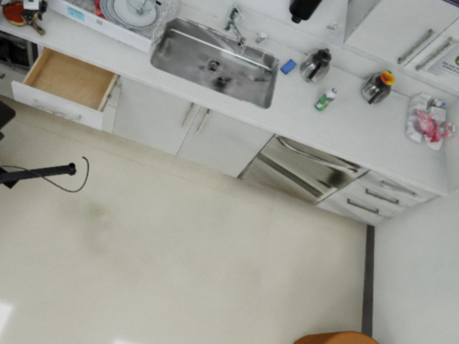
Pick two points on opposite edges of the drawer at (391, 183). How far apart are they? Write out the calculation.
Physical span ≈ 45.6 cm
Opposite edges: (363, 173), (430, 198)
Span in pixels = √((430 - 363)² + (198 - 173)²) = 72 px
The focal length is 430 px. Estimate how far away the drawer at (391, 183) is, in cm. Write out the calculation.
Depth = focal length · physical span / span in pixels = 430 · 45.6 / 72 = 272.3 cm
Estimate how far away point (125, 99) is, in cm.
250.5
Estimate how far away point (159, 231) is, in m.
2.777
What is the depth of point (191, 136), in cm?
268.5
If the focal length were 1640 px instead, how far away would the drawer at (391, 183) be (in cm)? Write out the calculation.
Depth = focal length · physical span / span in pixels = 1640 · 45.6 / 72 = 1038.7 cm
